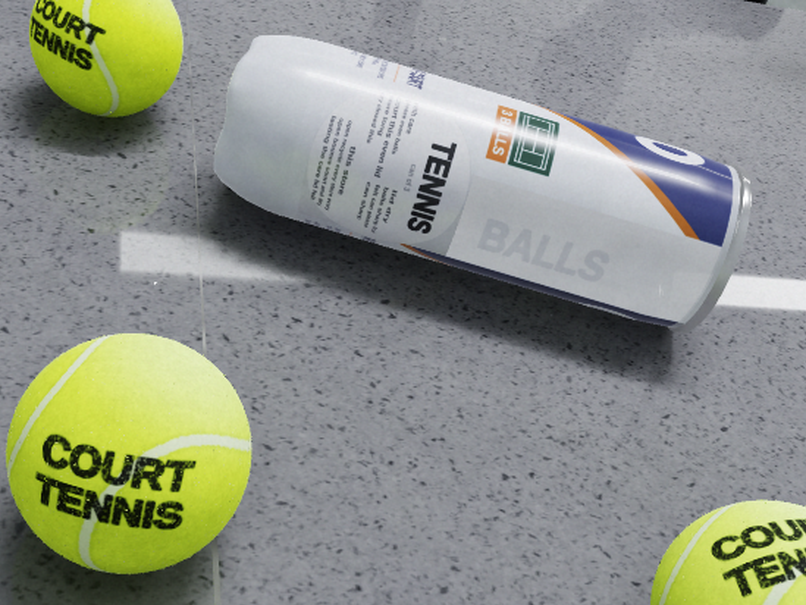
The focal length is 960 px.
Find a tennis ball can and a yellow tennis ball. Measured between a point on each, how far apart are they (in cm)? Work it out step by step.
Tennis ball can: at (469, 213), depth ≈ 37.8 cm
Yellow tennis ball: at (103, 483), depth ≈ 23.9 cm
Difference in the image plane ≈ 13.8 cm
Depth difference = 37.8 - 23.9 = 13.9 cm
Distance = sqrt(difference in the image plane^2 + depth difference^2) = sqrt(13.8^2 + 13.9^2) = 19.6 cm
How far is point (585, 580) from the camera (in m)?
0.32
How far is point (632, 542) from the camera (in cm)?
33.4
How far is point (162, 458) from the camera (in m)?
0.24
